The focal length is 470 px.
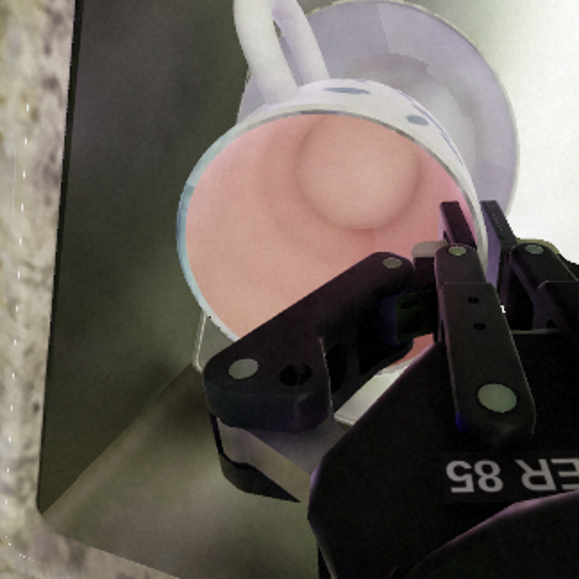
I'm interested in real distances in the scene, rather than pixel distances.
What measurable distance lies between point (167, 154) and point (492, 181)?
164mm

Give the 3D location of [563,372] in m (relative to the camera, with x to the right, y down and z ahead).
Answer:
(0.052, 0.015, 0.082)

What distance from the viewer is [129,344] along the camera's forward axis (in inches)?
11.07

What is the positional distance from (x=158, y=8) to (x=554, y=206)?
230 mm

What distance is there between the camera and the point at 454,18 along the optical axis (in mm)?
231

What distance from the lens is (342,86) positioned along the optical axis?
0.145 m

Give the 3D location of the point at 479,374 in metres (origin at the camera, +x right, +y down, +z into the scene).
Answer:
(0.032, 0.014, 0.076)

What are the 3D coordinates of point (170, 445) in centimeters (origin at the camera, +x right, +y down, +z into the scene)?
(-6.3, 8.7, 32.2)

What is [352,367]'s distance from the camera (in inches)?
4.54

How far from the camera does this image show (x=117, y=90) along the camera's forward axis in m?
0.190

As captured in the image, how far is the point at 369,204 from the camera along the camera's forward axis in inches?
8.84

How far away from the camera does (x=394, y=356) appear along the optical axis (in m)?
0.126

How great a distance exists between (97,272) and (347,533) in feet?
0.613

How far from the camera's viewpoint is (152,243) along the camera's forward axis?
0.261 m

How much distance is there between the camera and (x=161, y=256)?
0.902 ft
